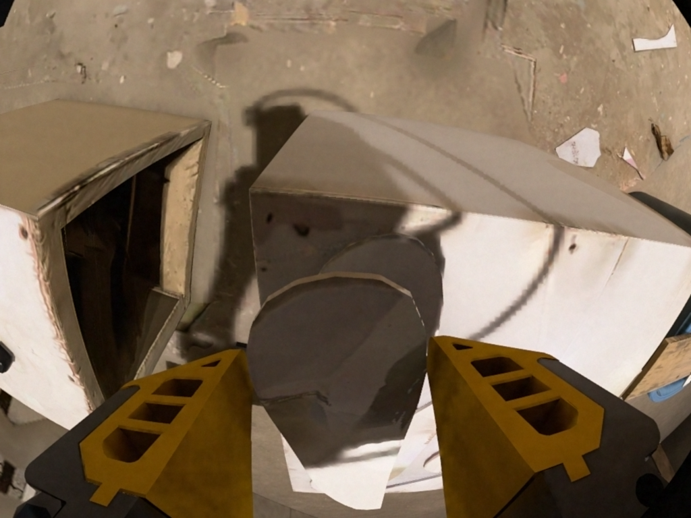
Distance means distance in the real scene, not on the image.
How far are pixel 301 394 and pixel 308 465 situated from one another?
0.052 metres

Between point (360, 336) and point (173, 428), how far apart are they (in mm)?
50

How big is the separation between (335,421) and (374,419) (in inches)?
0.52

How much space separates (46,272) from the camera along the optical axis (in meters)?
0.134

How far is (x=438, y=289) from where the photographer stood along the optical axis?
0.416ft

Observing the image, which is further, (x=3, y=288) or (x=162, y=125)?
(x=162, y=125)

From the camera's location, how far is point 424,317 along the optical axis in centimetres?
13.4

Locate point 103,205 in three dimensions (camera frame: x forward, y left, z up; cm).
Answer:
(41.4, 39.0, 8.7)

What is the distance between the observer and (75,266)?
438 mm

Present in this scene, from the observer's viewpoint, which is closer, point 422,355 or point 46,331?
point 422,355

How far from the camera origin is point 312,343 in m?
0.082

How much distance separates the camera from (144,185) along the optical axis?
403mm

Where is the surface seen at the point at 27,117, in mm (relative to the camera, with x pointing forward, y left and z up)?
(230, 394, 176)

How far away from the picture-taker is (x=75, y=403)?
21.1 centimetres

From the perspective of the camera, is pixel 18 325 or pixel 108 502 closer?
pixel 108 502

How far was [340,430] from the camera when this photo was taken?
0.103 m

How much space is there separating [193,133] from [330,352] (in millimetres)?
345
